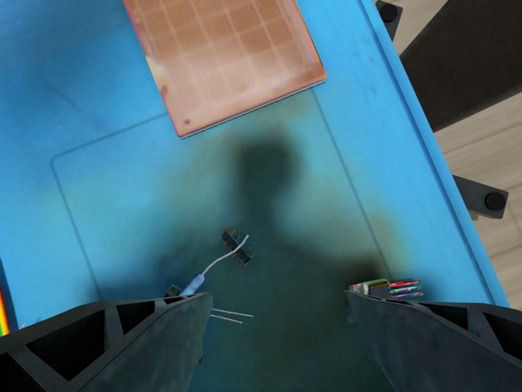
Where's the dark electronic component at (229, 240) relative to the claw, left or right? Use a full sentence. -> In this image, the dark electronic component at (229, 240) sits on the gripper's left.
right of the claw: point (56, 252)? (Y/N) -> N
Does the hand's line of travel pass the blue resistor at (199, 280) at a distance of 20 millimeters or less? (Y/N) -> N
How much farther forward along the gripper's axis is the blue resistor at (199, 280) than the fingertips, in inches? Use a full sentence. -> The axial distance from the jaws to the blue resistor at (199, 280) is 0.4 inches.
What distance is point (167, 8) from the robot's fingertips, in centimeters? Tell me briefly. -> Straight-line range from the fingertips to point (167, 8): 13.7 centimeters.
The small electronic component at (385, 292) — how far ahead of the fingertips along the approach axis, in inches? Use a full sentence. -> Only counting the approach direction, the small electronic component at (385, 292) is forward of the fingertip plane by 0.7 inches.
